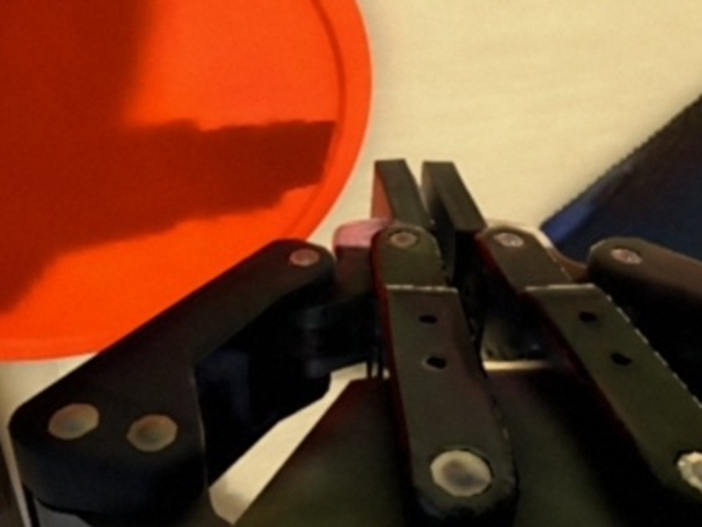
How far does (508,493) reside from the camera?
0.247ft

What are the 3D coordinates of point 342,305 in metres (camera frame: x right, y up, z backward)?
(-0.002, -0.007, -0.122)

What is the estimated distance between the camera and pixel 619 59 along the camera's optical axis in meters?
0.23

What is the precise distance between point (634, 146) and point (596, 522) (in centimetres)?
21.9

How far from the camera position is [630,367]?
0.309ft

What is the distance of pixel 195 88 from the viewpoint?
169mm

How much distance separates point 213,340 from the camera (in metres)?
0.10

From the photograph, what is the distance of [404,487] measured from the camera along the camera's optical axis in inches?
3.04

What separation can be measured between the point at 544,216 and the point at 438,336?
0.658 ft

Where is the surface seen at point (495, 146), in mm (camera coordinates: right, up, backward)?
(47, 40, -243)

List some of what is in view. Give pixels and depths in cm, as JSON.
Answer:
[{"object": "orange-red disc", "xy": [0, 103], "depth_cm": 15.2}]

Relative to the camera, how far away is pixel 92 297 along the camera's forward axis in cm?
20.9

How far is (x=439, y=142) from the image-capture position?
0.758 ft
